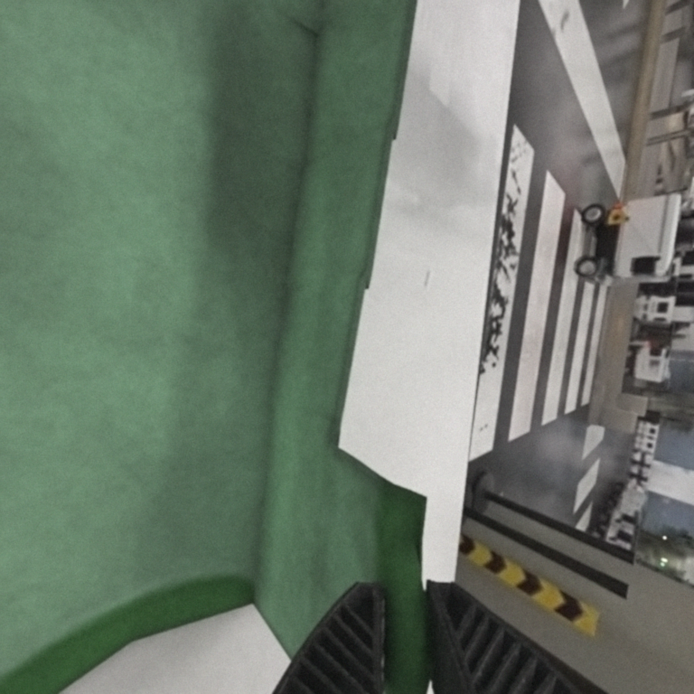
Find the distance between pixel (387, 460) and the camera.
a) 215 mm
b) 313 mm
c) 457 mm

b) 313 mm

Is pixel (62, 398) or is pixel (374, 113) the farther one from the camera?
a) pixel (62, 398)
b) pixel (374, 113)

b) pixel (374, 113)

How much distance separates the camera from pixel (60, 219)?
a) 84 mm
b) 131 mm

b) 131 mm

Give me the range from the camera to pixel (78, 380).
a) 141 mm
b) 308 mm
c) 64 mm

a) 141 mm

Measure pixel (51, 147) to pixel (78, 380), straight line.
a) 95 mm
b) 53 mm
c) 306 mm
d) 170 mm

a) 95 mm

Depth of pixel (51, 147) from the viewer?
a) 49 mm
b) 79 mm
c) 31 mm
d) 126 mm

d) 126 mm

